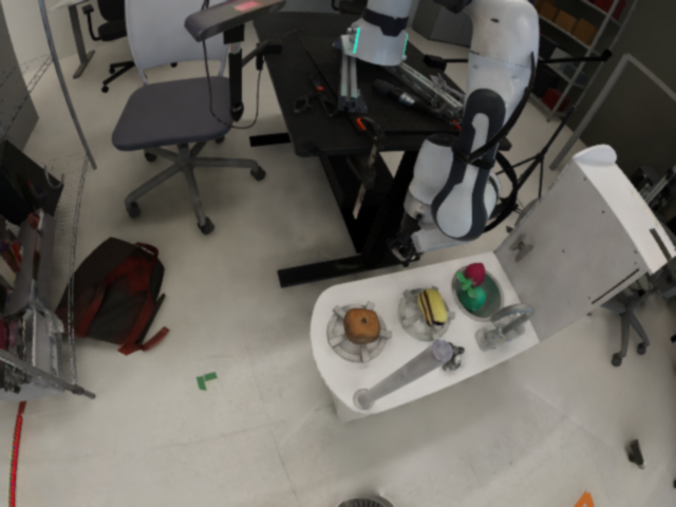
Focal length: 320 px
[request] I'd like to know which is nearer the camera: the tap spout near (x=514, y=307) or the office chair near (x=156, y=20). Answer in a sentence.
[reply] The nearer one is the tap spout.
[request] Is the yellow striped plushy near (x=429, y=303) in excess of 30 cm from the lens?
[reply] Yes
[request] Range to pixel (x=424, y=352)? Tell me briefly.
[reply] Around 33.0 cm.
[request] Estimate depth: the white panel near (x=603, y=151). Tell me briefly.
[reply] Roughly 56.6 cm.
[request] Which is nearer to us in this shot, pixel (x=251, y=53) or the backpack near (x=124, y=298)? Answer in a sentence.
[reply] Pixel (x=251, y=53) is the nearer one.
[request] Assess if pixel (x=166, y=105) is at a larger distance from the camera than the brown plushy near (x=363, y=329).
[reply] Yes
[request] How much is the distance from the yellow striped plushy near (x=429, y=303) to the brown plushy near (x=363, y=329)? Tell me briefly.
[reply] Straight line: 16.5 cm.
